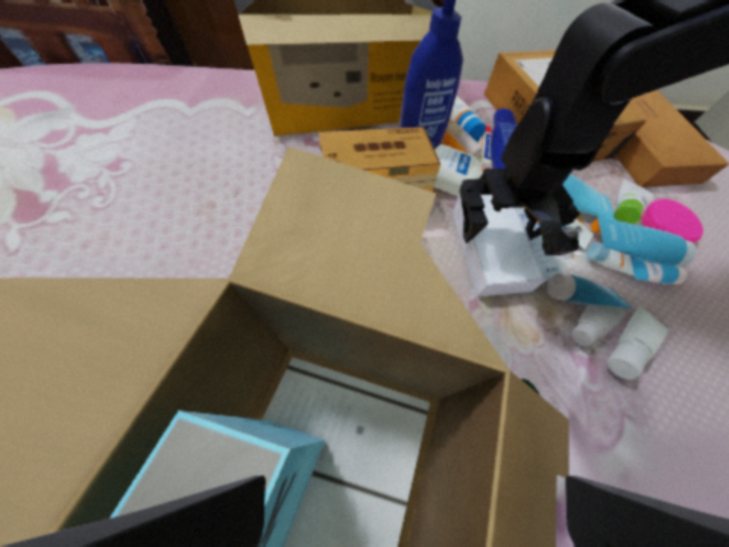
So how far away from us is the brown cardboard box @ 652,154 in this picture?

In camera coordinates, the brown cardboard box @ 652,154 has a depth of 48 centimeters.

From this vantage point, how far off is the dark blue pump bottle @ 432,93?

Along the camera's viewing axis, the dark blue pump bottle @ 432,93 is 42 centimeters out.

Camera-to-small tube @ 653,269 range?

By my estimate, the small tube @ 653,269 is 40 centimeters from the camera.

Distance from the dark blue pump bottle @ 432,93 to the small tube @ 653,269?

As the crow flies, the small tube @ 653,269 to the dark blue pump bottle @ 432,93 is 46 centimeters.

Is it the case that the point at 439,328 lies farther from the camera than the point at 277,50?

nope

